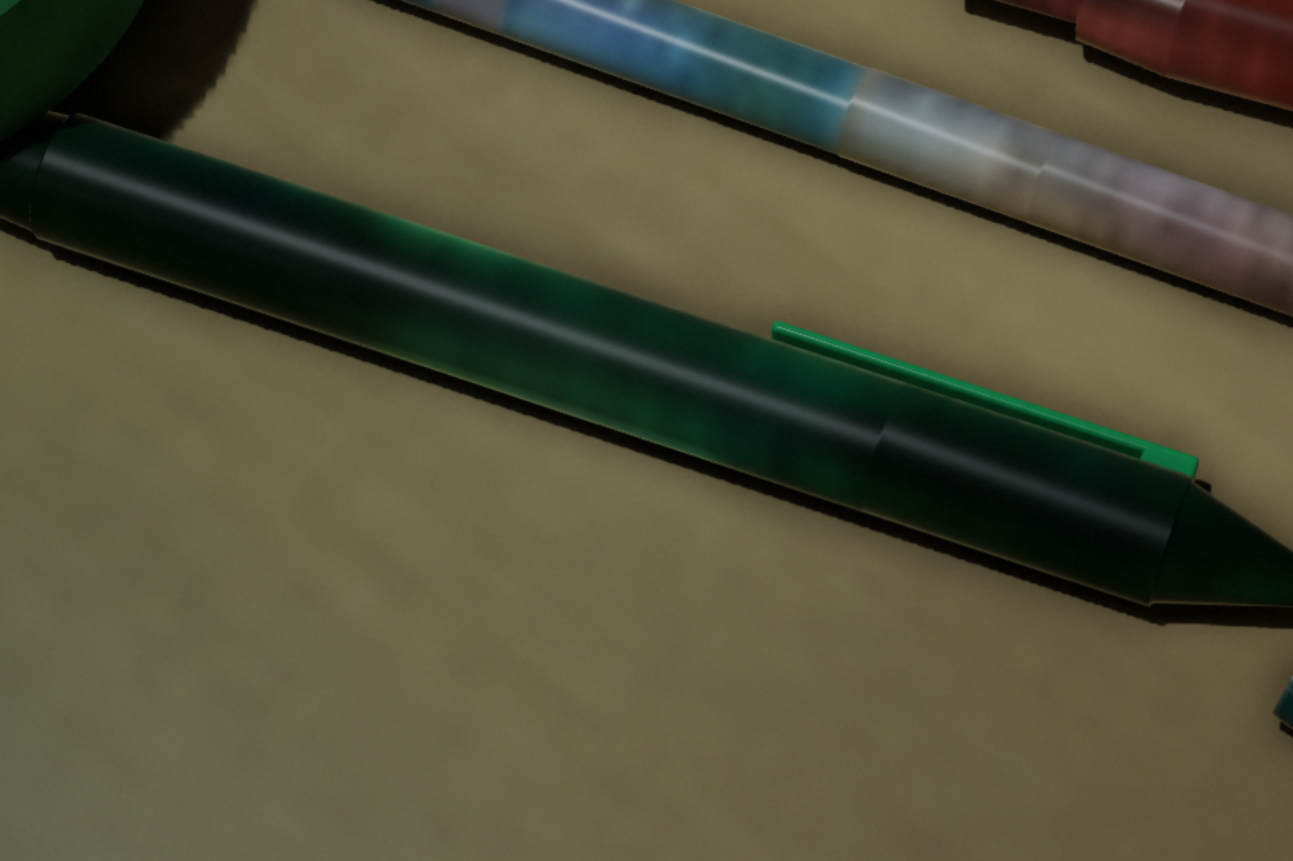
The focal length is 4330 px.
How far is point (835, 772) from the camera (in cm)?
37.7
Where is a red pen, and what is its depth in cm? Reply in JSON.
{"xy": [1216, 42], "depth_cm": 39.5}
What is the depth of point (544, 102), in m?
0.404
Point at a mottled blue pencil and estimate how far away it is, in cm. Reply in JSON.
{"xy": [1150, 216], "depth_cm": 39.0}
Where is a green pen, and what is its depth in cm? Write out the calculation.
Pixel: (937, 454)
Endpoints: (599, 424), (641, 296)
Span in pixels = sqrt((641 - 599)**2 + (424 - 296)**2) = 135 px
True span ~ 1.2 cm
Distance = focal length * true span / span in pixels = 4330 * 1.2 / 135 = 38.5 cm
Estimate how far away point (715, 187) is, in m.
0.401
